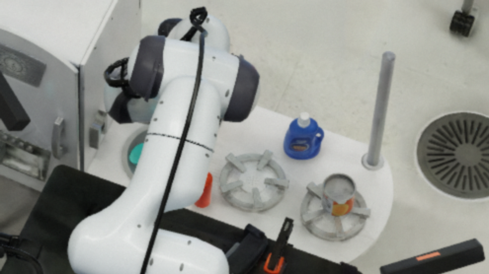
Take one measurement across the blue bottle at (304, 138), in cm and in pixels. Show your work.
Real size: about 7.7 cm
Edges: (284, 138), (323, 138)
Size in the image = 323 - 284 = 39 px
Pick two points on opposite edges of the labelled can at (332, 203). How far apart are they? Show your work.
Real size: about 6.1 cm
Edges: (321, 202), (352, 206)
Size in the image = sqrt((352 - 321)^2 + (206 - 202)^2) = 31 px
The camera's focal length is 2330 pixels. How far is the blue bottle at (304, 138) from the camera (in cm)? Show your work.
Depth = focal length * real size / size in the image = 2330 * 7.7 / 39 = 460.0 cm
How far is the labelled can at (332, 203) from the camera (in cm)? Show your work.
Depth = focal length * real size / size in the image = 2330 * 6.1 / 31 = 458.5 cm
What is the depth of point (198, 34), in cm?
382.6
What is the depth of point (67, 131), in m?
4.39
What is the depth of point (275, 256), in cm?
409.8
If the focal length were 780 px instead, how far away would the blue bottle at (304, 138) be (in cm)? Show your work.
Depth = focal length * real size / size in the image = 780 * 7.7 / 39 = 154.0 cm
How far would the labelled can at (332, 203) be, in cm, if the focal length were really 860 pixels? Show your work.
Depth = focal length * real size / size in the image = 860 * 6.1 / 31 = 169.2 cm
